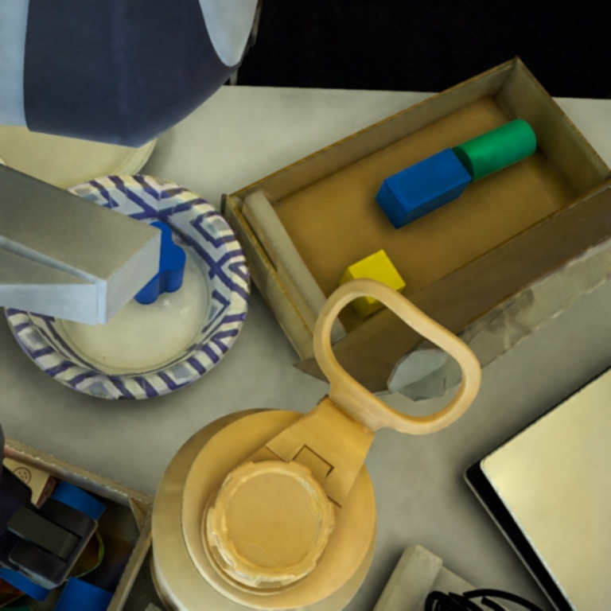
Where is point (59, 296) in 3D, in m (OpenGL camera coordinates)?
(-0.083, 0.003, -0.279)

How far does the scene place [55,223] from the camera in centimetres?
29.2

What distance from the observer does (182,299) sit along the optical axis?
1.822 feet

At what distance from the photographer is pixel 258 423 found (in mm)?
299

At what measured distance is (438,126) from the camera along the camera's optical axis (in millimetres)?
638

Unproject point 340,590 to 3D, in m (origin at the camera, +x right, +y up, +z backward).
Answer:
(0.013, -0.107, -0.312)

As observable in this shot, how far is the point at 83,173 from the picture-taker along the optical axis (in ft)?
1.89

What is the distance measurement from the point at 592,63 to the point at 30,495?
160.1 cm

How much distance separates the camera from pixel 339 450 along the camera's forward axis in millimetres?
294

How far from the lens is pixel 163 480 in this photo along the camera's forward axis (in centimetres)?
32.4

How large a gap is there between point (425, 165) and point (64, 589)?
362 mm

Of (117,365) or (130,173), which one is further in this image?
(130,173)

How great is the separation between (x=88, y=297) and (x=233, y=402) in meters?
0.27

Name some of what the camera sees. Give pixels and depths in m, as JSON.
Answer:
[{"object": "green cylinder block", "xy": [511, 140], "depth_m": 0.609}, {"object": "long blue block", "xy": [424, 187], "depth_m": 0.583}]

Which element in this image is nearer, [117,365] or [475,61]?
[117,365]

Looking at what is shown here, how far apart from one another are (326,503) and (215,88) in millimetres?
132

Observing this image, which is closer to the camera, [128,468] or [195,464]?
[195,464]

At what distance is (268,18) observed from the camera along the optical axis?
62.41 inches
